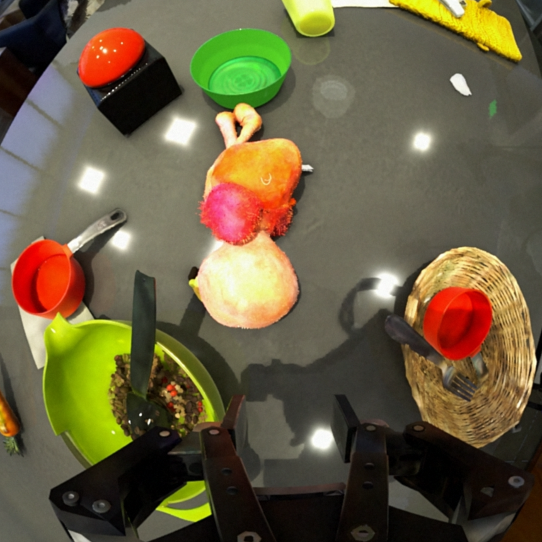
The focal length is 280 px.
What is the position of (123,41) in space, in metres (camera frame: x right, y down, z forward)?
(-0.163, -0.242, 0.204)

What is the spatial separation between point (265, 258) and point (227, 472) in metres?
0.174

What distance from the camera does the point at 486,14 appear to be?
0.275 m

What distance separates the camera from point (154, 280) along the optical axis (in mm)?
170

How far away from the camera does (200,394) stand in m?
0.261

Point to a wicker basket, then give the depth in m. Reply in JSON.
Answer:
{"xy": [442, 264], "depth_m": 0.230}

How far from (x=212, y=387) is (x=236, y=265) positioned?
10.3 centimetres

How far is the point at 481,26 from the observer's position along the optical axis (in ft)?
0.915

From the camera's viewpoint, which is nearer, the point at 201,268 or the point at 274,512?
the point at 274,512

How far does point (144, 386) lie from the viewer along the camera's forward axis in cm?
21.1

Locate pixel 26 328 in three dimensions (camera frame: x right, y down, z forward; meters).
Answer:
(-0.350, 0.092, 0.297)

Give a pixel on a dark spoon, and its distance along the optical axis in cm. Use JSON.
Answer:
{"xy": [141, 344], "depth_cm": 19.8}

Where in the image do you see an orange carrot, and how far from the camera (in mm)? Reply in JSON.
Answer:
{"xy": [0, 407], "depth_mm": 256}

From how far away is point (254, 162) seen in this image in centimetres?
21.9

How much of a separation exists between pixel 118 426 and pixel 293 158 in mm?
343

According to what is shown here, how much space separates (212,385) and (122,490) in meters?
0.163

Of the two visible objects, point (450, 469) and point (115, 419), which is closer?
point (450, 469)

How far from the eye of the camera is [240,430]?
0.118 metres

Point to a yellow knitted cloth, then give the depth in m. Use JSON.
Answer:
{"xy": [498, 40], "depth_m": 0.274}

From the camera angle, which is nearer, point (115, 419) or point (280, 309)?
point (280, 309)

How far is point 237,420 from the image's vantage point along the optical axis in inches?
4.45
